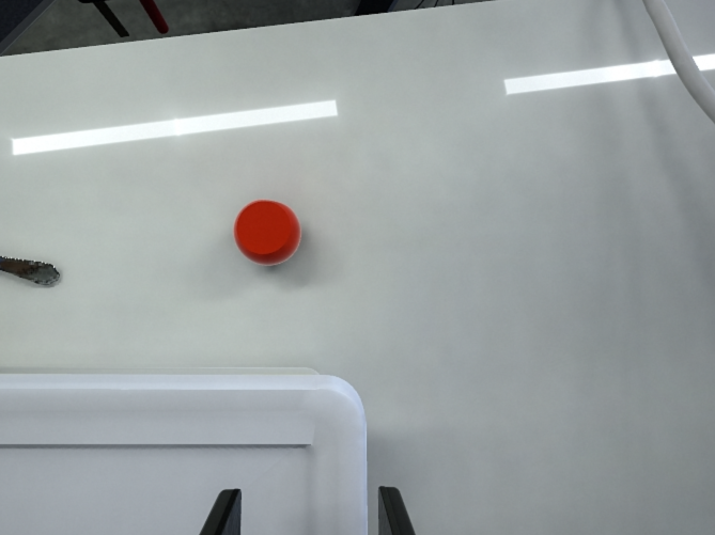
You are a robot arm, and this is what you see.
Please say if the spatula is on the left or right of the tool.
left
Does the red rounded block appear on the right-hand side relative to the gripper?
nope
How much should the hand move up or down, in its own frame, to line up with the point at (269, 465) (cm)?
down: 1.4cm
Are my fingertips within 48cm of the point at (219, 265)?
yep
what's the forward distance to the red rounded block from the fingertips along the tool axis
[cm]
13.2cm
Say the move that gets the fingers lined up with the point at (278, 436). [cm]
left: 1.7cm, up: 0.2cm
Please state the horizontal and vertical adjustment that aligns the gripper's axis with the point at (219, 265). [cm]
left: 9.0cm, up: 8.8cm
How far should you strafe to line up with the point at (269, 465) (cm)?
left: 2.1cm
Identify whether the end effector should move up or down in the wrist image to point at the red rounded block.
up
